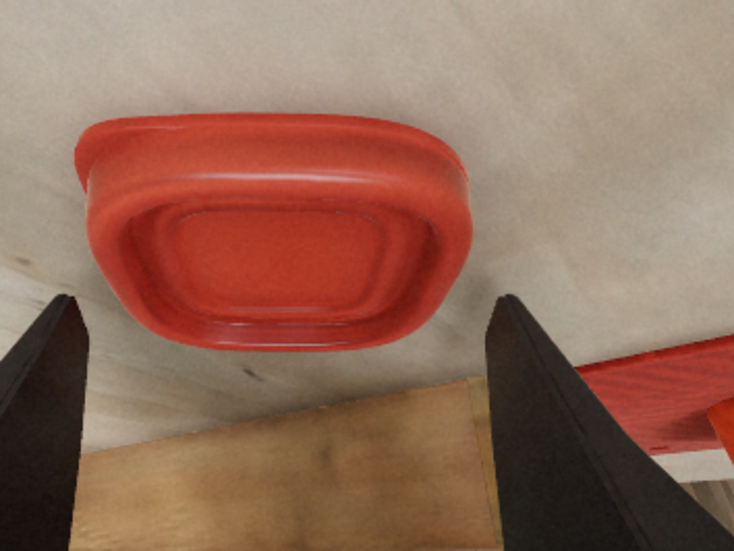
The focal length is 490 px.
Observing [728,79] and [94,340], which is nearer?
[728,79]

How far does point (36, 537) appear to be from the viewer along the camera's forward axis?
7.0 centimetres

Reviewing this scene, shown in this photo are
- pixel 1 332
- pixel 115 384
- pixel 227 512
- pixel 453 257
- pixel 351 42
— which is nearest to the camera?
pixel 351 42

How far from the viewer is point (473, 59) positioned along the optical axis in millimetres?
64

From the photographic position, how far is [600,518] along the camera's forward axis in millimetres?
65

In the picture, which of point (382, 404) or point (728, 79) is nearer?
point (728, 79)

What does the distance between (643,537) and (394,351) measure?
9.8cm

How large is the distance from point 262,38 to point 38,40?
2.8cm

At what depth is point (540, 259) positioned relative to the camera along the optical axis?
0.365 feet

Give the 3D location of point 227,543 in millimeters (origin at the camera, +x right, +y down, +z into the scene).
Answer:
(-60, 112, 203)

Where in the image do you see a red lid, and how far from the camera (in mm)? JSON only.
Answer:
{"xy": [185, 222], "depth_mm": 79}

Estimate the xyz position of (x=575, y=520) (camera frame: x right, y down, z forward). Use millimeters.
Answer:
(26, 32, 70)

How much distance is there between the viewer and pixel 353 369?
0.554 feet

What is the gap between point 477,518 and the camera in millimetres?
161

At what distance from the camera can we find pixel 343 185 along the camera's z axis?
65 millimetres

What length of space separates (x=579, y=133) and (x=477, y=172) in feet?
0.050

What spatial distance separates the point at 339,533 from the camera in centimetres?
18.1

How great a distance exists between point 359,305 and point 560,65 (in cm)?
6.1
